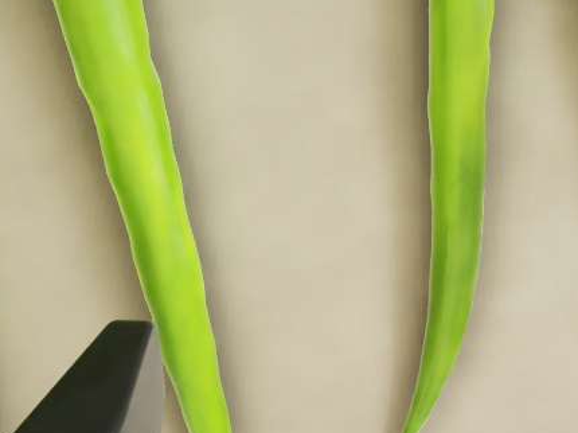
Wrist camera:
**Question:** Is pixel x=436, y=387 left or right of the gripper, and by how much (inches)? Number only. Count left as positive.
**Answer:** -0.4

**Question:** What forward distance along the gripper's axis separates the fingertips from pixel x=436, y=387 (inches)? Number only.
**Answer:** 4.4

